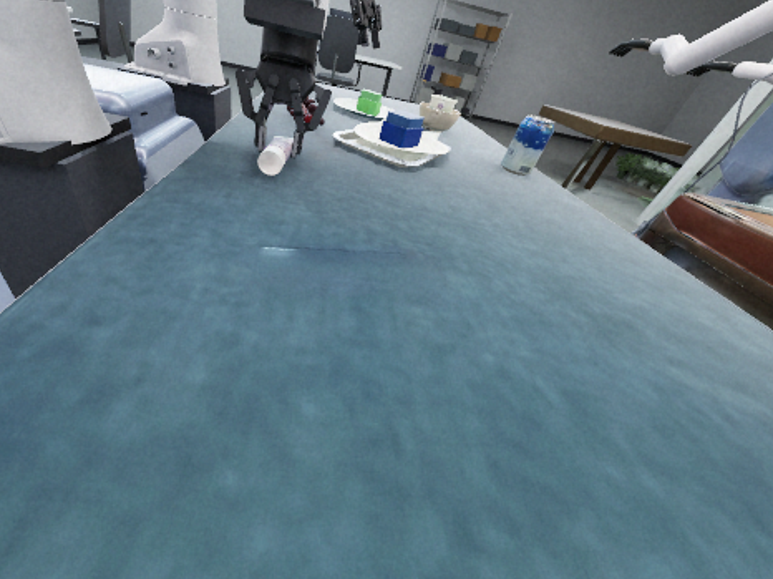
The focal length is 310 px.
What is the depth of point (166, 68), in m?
0.746
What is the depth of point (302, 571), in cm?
12.8
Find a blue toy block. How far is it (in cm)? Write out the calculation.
Location: (402, 125)
Edge pixels: (381, 122), (421, 135)
Size in the image = sqrt((421 - 381)**2 + (135 - 122)**2) = 42 px
Actual size ~ 8.8 cm
Distance from the camera = focal length * actual size / size in the image = 310 * 8.8 / 42 = 65.0 cm
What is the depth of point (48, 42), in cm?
33.4
